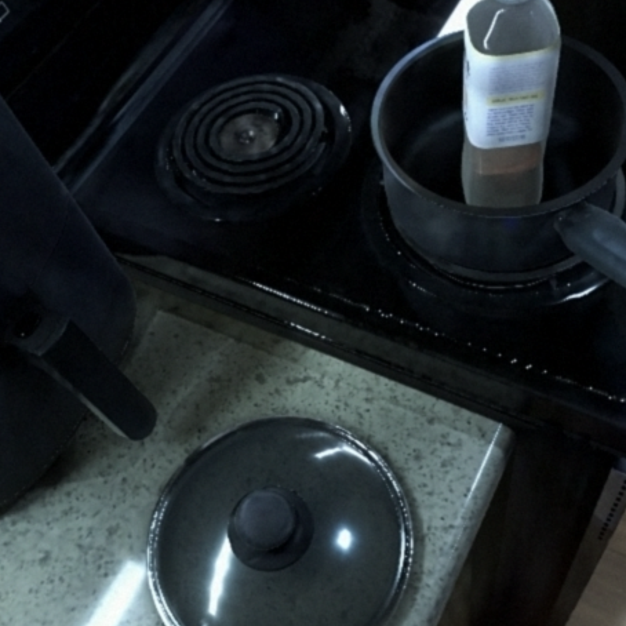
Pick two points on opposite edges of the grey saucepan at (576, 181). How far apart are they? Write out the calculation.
Real span ≈ 15.1 cm
Opposite edges: (542, 264), (622, 75)
Span in pixels = √((622 - 542)² + (264 - 75)²) = 205 px
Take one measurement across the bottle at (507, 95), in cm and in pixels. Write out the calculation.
Real span ≈ 6.1 cm
Opposite edges: (463, 95), (554, 97)
Span in pixels = √((554 - 463)² + (97 - 95)²) = 91 px
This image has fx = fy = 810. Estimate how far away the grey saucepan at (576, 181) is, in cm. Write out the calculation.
Distance from the camera = focal length · real span / span in pixels = 810 · 15.1 / 205 = 59.7 cm
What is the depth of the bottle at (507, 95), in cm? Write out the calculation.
Distance from the camera = focal length · real span / span in pixels = 810 · 6.1 / 91 = 54.3 cm
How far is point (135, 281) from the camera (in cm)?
75.8
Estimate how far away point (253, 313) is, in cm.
69.0
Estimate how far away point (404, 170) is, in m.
0.686
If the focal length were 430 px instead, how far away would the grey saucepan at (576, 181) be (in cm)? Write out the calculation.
Distance from the camera = focal length · real span / span in pixels = 430 · 15.1 / 205 = 31.7 cm
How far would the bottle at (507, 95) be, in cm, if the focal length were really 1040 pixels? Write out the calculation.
Distance from the camera = focal length · real span / span in pixels = 1040 · 6.1 / 91 = 69.7 cm
